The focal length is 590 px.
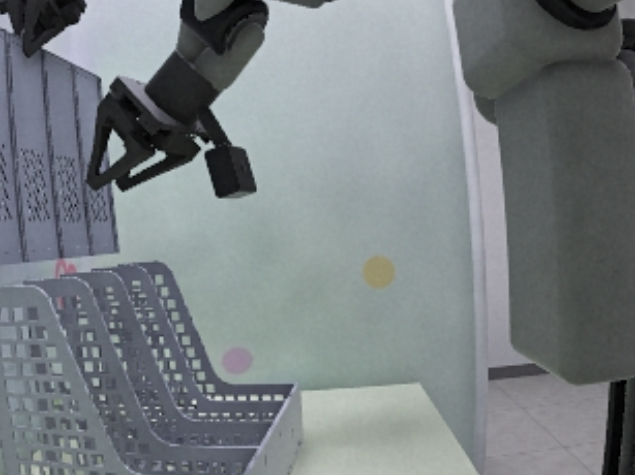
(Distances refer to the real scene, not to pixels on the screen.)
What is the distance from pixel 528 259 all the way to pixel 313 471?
1.184 feet

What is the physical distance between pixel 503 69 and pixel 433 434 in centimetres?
50.2

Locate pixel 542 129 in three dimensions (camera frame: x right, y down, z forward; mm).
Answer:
(200, -96, 494)

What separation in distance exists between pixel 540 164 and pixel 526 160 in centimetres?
3.5

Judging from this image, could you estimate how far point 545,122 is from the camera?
1.600ft

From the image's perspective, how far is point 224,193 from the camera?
0.474 metres

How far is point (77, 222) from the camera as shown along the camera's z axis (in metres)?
0.694

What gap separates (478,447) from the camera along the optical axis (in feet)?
3.467

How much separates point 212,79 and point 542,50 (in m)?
0.279

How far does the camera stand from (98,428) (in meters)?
0.478

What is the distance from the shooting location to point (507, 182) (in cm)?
60.0

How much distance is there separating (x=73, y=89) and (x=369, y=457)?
0.615 m

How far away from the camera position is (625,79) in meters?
0.467

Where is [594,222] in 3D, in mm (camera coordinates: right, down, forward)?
(235, -15, 467)

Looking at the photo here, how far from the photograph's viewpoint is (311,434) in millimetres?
821

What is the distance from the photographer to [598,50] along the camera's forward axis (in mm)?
459

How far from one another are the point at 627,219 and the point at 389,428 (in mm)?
489

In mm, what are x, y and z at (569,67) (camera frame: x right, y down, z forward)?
(219, -145, 466)
